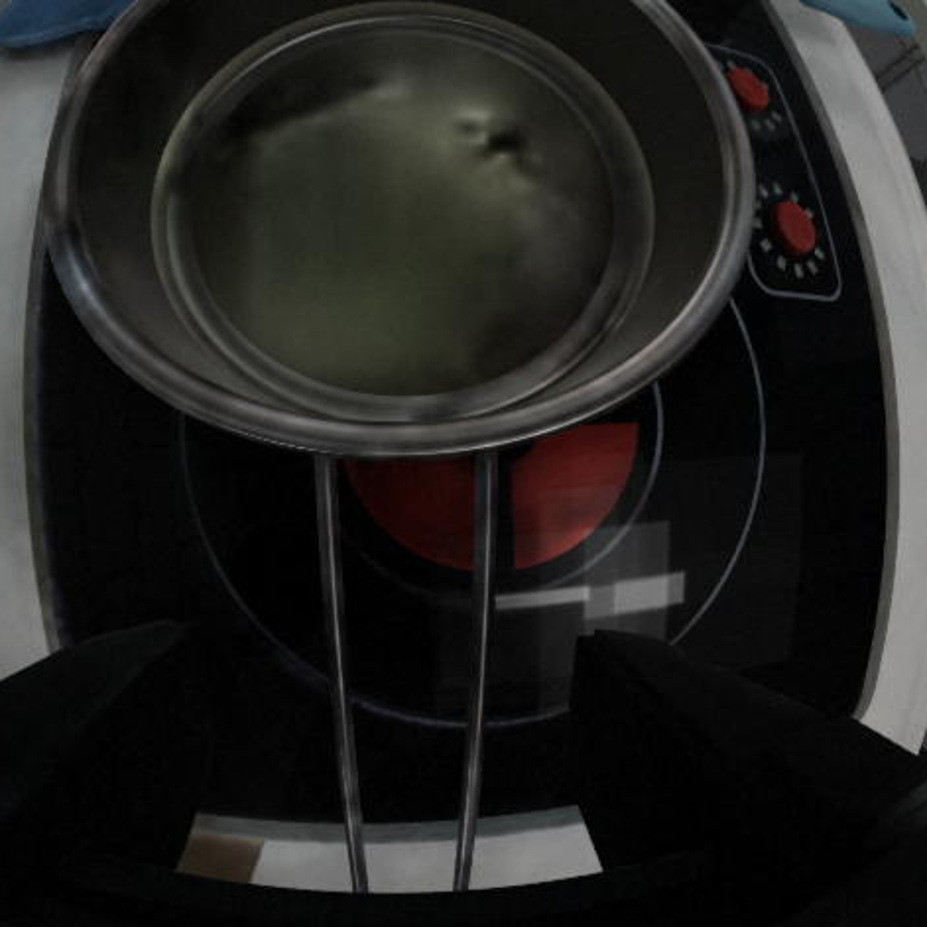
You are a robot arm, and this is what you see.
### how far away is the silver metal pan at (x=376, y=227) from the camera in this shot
8.0 centimeters.

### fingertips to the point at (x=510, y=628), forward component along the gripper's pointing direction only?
1.8 centimeters.

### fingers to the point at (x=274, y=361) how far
5.5 centimeters.

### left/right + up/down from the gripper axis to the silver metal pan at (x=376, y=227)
0.1 centimeters to the left, 7.2 centimeters up.

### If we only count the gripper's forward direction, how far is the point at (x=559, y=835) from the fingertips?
2.0 centimeters.

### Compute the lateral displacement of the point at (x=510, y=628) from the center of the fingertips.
2.2 centimeters to the right.

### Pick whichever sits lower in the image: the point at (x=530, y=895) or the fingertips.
The point at (x=530, y=895).

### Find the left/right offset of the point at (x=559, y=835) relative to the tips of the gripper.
3.9 centimeters to the right.

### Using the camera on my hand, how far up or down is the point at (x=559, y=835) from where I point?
5.0 centimeters down.

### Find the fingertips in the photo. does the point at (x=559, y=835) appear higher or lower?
Lower.

